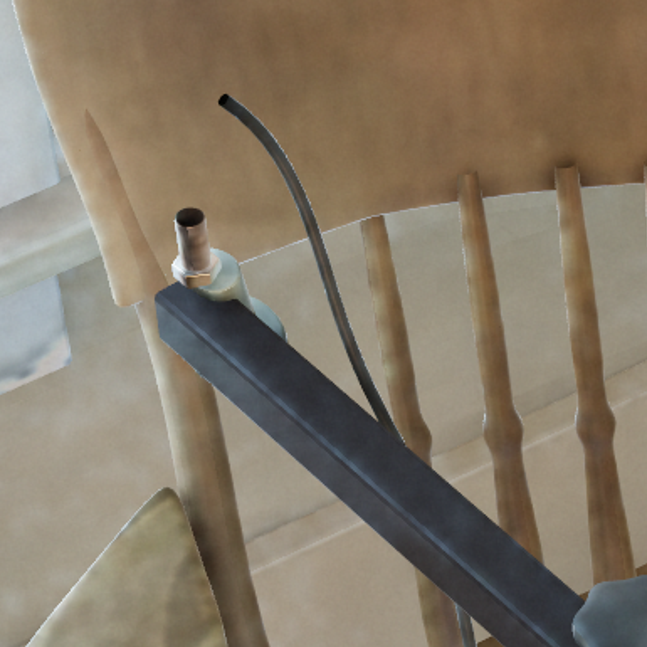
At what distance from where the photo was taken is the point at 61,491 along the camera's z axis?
229.1 centimetres

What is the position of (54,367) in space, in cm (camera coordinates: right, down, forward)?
(-14.0, 2.3, 217.2)

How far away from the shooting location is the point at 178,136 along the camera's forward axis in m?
1.629

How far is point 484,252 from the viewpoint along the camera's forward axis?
65.84 inches

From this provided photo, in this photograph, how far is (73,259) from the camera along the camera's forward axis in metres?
2.077

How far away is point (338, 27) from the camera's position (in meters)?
1.623

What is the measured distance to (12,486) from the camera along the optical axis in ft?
7.417

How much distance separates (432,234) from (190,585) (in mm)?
658

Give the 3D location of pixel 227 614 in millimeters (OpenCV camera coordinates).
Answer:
(-39, 119, 1705)

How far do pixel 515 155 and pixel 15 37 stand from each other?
0.432 m

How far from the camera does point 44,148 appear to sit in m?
2.073

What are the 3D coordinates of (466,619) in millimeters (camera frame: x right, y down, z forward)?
(46, 95, 1345)

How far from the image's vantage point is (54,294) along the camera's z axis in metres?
2.141

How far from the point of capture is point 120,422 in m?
2.266

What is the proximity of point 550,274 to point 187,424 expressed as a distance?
2.407 ft
